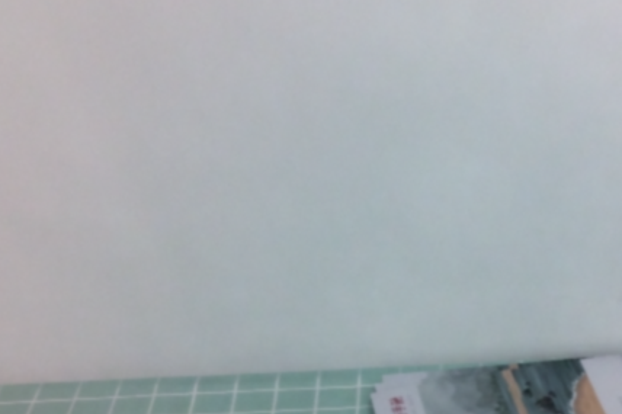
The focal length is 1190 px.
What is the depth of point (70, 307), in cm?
135.0
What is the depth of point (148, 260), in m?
1.317
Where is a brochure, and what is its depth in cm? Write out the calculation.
Pixel: (464, 371)
Edge pixels: (382, 379), (586, 357)
Span in pixels = sqrt((586 - 382)^2 + (379 - 357)^2) = 205 px
Real span ≈ 23.6 cm
Depth = focal length * real span / span in pixels = 1190 * 23.6 / 205 = 137.0 cm
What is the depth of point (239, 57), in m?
1.195
